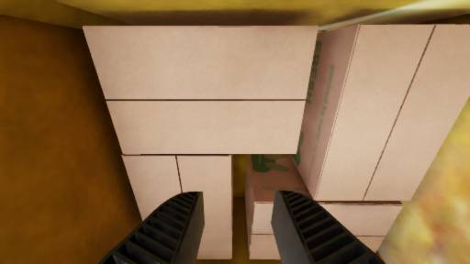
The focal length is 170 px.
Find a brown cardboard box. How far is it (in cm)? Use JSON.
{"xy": [261, 68], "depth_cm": 14.1}
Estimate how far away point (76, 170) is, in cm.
14.3
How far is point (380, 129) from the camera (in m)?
0.164
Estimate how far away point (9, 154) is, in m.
0.102
